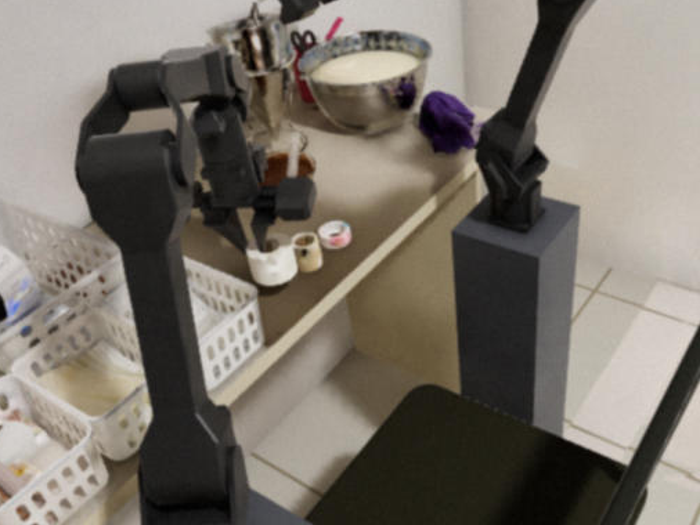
The distance between the lens and the spot at (31, 408) is 84.3 centimeters.
In this image, the depth of the large white roll located at (277, 265) is roughly 94.3 centimeters.
The spot at (414, 292) sits 166.3 centimeters from the camera.
The distance of the spot at (31, 408) from the large white roll located at (277, 265) is about 32.6 centimeters.
Of the spot at (269, 207) and the spot at (429, 452), the shallower in depth is the spot at (269, 207).
